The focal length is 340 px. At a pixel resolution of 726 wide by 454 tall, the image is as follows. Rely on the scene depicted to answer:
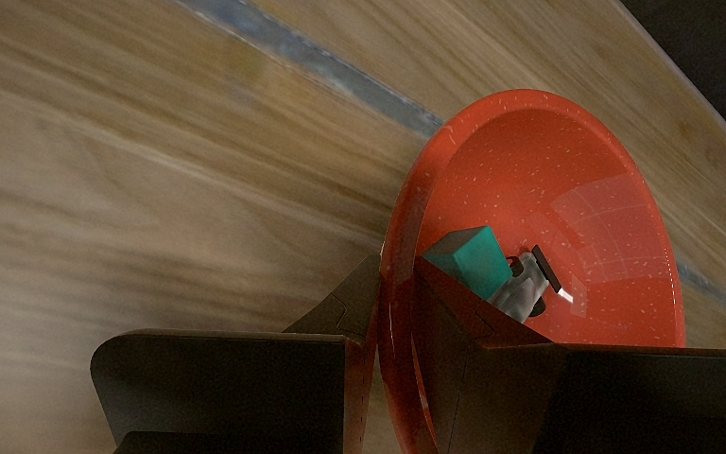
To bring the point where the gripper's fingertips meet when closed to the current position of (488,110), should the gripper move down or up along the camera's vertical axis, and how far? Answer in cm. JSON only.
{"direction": "up", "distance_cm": 5.3}

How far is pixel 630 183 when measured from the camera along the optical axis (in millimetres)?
157

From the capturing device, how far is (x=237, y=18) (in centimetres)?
15.8

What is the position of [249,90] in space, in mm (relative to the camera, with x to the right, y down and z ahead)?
(-52, -63, 156)

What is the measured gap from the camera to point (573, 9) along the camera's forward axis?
0.307m

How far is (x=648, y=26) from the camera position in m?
0.400

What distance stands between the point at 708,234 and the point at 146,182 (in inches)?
21.12

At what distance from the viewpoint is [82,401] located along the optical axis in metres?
0.115

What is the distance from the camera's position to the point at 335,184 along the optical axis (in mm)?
171

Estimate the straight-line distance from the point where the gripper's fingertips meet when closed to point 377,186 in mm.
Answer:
79

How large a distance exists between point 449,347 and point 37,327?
0.132 m

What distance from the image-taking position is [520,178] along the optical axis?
17.2cm

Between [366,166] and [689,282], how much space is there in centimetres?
37.7

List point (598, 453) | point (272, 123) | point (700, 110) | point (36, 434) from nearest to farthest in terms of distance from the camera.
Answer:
point (598, 453)
point (36, 434)
point (272, 123)
point (700, 110)

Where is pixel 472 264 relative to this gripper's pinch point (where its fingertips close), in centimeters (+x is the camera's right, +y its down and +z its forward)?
(3.5, 0.1, 2.4)

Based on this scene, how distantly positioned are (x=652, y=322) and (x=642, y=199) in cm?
5.9

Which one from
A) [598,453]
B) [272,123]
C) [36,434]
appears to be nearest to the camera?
[598,453]

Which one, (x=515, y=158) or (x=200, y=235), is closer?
(x=200, y=235)

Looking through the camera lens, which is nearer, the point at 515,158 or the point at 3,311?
the point at 3,311

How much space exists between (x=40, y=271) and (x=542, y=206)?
21.6 cm

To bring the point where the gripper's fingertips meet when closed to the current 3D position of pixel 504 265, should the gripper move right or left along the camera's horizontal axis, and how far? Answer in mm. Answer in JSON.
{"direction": "right", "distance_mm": 51}

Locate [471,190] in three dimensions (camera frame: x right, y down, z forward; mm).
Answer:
(54, -18, 169)

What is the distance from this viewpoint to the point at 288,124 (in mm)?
163

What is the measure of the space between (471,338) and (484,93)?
0.709 feet

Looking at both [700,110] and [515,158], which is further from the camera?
[700,110]

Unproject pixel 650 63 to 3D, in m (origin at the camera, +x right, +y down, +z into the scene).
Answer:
(0.314, -0.178, 0.371)

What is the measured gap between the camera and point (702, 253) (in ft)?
1.210
